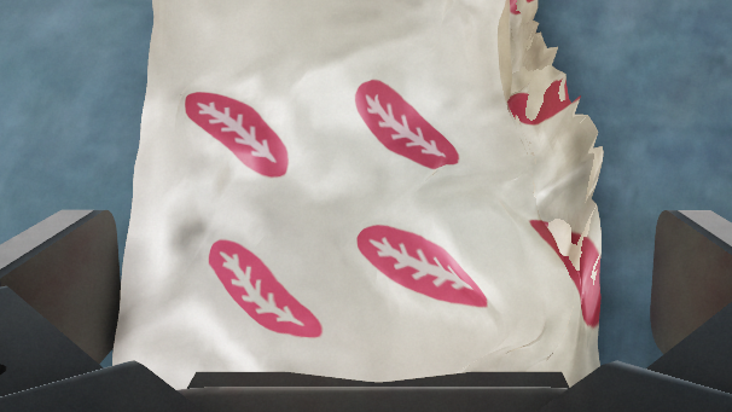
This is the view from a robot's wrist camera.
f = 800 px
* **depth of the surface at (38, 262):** 4.0 inches
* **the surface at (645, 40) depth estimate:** 7.1 inches
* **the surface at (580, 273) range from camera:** 5.4 inches
